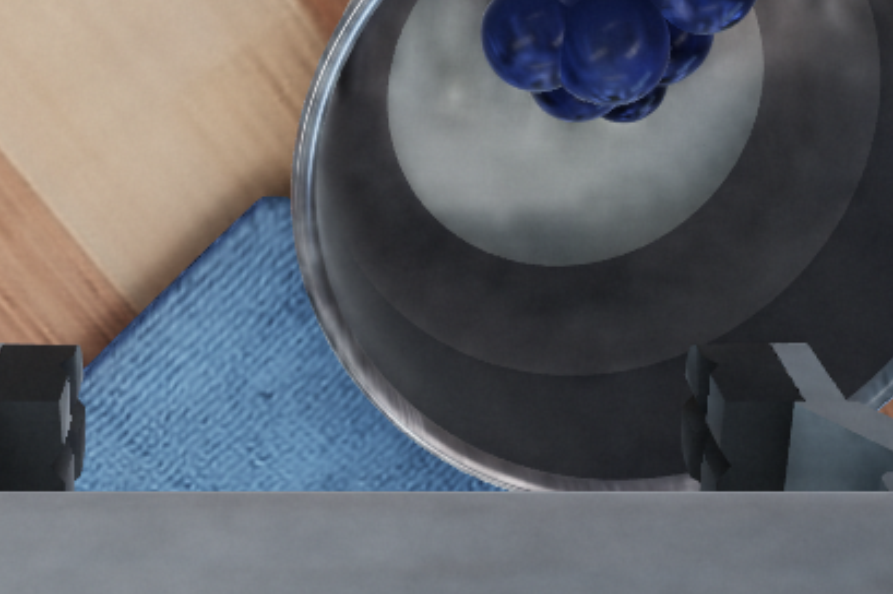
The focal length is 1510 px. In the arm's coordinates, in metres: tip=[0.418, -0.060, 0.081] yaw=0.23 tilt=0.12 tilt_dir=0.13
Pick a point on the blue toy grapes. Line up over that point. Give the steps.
Blue toy grapes: pixel (662, 5)
Going straight down, the gripper lands at: (323, 195)
Error right in the picture ≈ 0.056 m
Error up in the picture ≈ 0.033 m
Picture right, in the arm's axes = (cos(yaw), sin(yaw)) = (cos(0.23), sin(0.23)) = (0.974, 0.228)
Picture up, in the arm's axes = (-sin(yaw), cos(yaw)) = (-0.228, 0.974)
Move = error right × picture right + error up × picture up = 0.056 × (0.974, 0.228) + 0.033 × (-0.228, 0.974) = (0.047, 0.045) m
New position = tip + move = (0.418, -0.060) + (0.047, 0.045) = (0.465, -0.015) m
Distance to move = √(0.047² + 0.045²) = 0.065 m
Lined up already (within 0.02 m)? 0.065 ≥ 0.02, so no
